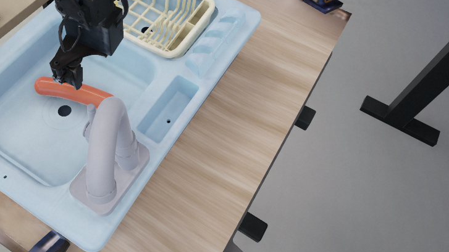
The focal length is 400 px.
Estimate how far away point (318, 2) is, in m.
0.693
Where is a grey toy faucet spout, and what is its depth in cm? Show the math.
Position in the image: (104, 141)
Edge pixels: (102, 204), (120, 98)
Size in pixels = √((120 - 102)² + (204 - 98)²) = 108 px
Actual size ≈ 8.2 cm
Distance = focal length × actual size / size in pixels = 400 × 8.2 / 108 = 30.4 cm
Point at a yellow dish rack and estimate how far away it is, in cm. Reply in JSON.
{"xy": [178, 50], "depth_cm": 53.0}
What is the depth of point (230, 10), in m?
0.563
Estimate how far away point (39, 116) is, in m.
0.538
